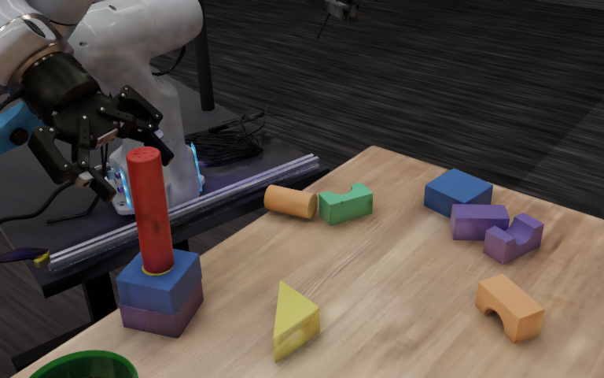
longest dimension the small green block near (x=359, y=194)
(A) 8.5 cm (B) 29.7 cm (C) 15.9 cm
(A)
What's the actual width across the red cylinder block near (x=160, y=237)?
(A) 3.7 cm (B) 2.0 cm
(A)
Teleop here, how wide is the purple notched block near (x=510, y=249) so I can set the jaws?
(A) 4.5 cm (B) 2.8 cm
(A)
What's the actual width across the small green block near (x=359, y=194)?
(A) 8.5 cm (B) 4.3 cm
(B)
